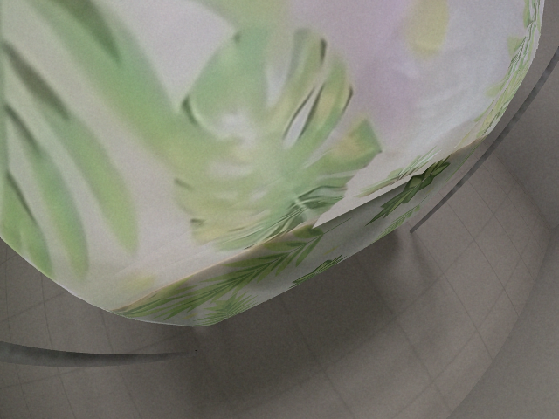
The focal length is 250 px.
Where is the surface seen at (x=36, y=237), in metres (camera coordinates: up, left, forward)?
(-0.020, 0.171, 0.111)

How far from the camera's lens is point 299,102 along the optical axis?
0.15 metres

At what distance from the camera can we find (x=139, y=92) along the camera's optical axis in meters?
0.09

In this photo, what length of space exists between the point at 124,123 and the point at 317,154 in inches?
6.04

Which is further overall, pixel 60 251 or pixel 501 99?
pixel 501 99

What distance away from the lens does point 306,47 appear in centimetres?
11.3

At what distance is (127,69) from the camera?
0.08m

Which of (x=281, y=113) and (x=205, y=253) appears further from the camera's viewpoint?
(x=205, y=253)

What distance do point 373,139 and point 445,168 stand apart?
0.49m

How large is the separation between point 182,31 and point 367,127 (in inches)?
6.23

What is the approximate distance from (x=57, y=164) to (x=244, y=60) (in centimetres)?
11.1

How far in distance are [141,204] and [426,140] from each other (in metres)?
0.28

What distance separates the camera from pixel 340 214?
0.38 metres

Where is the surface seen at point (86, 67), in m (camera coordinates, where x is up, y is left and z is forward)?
(0.058, 0.079, 0.066)

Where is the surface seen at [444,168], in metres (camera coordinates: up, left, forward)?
(0.106, -0.420, 0.523)

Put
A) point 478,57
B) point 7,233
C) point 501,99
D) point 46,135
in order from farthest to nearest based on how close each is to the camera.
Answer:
point 501,99
point 478,57
point 7,233
point 46,135

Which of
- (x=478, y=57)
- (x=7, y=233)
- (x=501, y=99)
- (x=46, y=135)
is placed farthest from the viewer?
(x=501, y=99)

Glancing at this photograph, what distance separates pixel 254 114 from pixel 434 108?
0.546 ft

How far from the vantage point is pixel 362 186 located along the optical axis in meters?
0.28

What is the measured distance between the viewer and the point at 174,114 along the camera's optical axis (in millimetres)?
111

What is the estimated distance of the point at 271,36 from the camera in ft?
0.33

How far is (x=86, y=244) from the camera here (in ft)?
0.48

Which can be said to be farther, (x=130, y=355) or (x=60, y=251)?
(x=130, y=355)
